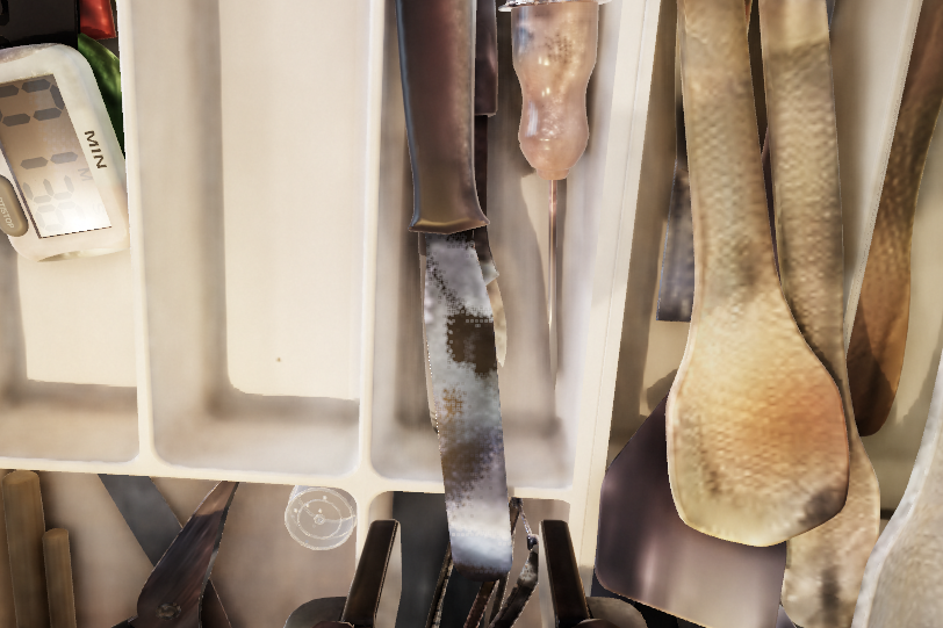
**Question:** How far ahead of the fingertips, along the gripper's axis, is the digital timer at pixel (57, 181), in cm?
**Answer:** 12.0 cm

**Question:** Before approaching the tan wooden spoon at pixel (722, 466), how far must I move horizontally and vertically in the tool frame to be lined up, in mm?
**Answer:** 101 mm right and 22 mm down

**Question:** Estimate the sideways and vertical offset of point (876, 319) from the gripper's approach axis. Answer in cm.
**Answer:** 18.6 cm right and 2.7 cm up

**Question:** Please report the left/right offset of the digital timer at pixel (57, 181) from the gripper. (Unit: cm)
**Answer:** 17.4 cm left

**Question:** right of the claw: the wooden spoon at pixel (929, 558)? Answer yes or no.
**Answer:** yes

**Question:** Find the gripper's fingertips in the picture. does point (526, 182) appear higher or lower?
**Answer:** higher

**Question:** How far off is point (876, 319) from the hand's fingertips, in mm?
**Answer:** 230 mm

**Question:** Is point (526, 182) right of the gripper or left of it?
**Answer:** right

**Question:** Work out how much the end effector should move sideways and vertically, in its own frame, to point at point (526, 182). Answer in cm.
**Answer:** 2.4 cm right and 8.9 cm up

